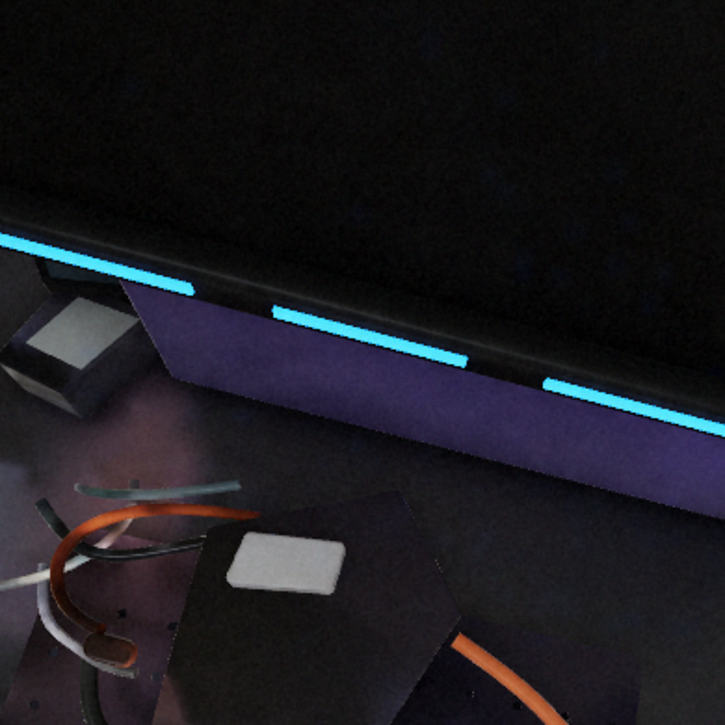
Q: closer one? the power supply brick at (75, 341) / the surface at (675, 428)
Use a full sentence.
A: Weighing the power supply brick at (75, 341) against the surface at (675, 428) for camera distance, the nearer is the surface at (675, 428).
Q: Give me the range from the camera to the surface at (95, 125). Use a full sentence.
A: From where the picture was taken, the surface at (95, 125) is about 316 mm away.
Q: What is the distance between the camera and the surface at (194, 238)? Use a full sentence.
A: In this image, the depth of the surface at (194, 238) is roughly 349 mm.
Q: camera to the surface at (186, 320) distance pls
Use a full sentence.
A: Seen from the camera, the surface at (186, 320) lies at a depth of 398 mm.
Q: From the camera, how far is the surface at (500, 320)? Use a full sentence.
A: The depth of the surface at (500, 320) is 335 mm.
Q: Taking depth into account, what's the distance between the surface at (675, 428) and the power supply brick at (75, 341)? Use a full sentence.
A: The surface at (675, 428) and the power supply brick at (75, 341) sit about 300 mm from each other.
